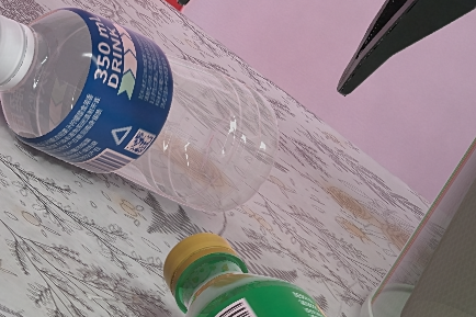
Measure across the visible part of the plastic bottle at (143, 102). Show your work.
Real size ≈ 5.7 cm
Edge pixels: (114, 173), (165, 53)
Apparent size = √((165 − 114)² + (173 − 53)²) = 130 px
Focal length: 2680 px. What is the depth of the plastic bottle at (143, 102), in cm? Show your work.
Distance = focal length × real size / apparent size = 2680 × 5.7 / 130 = 117.5 cm
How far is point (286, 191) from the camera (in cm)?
135.9
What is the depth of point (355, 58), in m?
1.08
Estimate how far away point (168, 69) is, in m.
1.17
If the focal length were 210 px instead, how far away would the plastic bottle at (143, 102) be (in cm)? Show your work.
Distance = focal length × real size / apparent size = 210 × 5.7 / 130 = 9.2 cm
